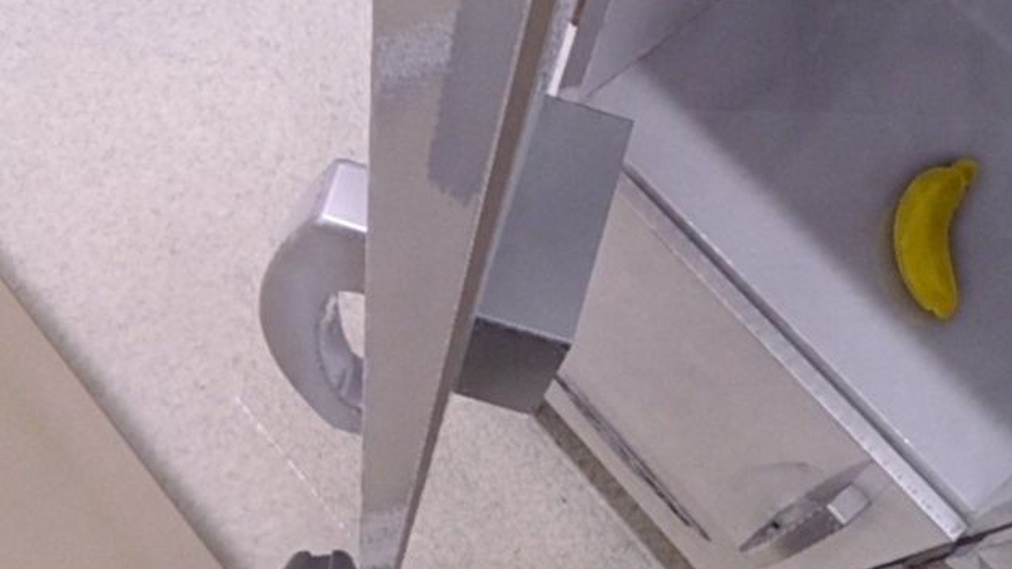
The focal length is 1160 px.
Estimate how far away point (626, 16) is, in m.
0.457
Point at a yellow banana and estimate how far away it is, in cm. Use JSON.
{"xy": [919, 253], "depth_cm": 46.3}
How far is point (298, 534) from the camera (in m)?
0.822
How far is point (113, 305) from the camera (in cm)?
88.2
